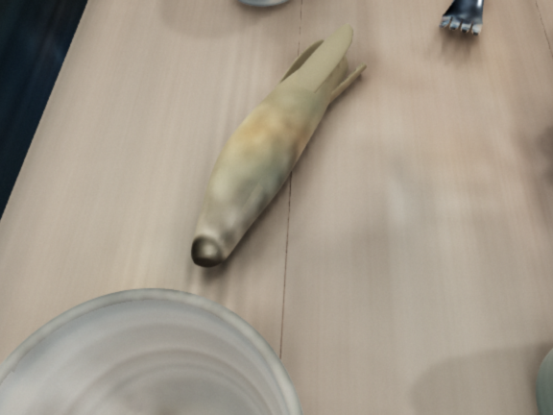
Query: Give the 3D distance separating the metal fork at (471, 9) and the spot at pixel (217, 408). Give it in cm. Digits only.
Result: 28.1
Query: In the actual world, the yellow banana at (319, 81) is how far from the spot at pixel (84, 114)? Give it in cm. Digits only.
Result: 13.8
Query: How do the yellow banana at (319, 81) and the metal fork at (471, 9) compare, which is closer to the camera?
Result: yellow banana
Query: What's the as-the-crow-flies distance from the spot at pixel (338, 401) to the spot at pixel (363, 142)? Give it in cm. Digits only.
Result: 13.5
